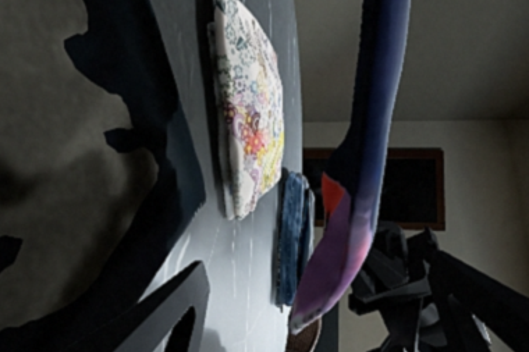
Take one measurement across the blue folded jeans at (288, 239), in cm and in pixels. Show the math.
True span: about 32.0 cm
Opposite edges: (281, 306), (297, 172)
Span in the image = sqrt((297 - 281)^2 + (306 - 172)^2) = 135 px
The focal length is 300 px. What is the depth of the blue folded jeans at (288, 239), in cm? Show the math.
Distance from the camera = focal length * true span / span in the image = 300 * 32.0 / 135 = 71.1 cm
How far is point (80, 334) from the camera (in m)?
0.15
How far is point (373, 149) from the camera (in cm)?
10.7
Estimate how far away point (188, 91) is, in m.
0.31
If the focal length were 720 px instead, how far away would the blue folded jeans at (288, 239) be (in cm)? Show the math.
Distance from the camera = focal length * true span / span in the image = 720 * 32.0 / 135 = 170.7 cm
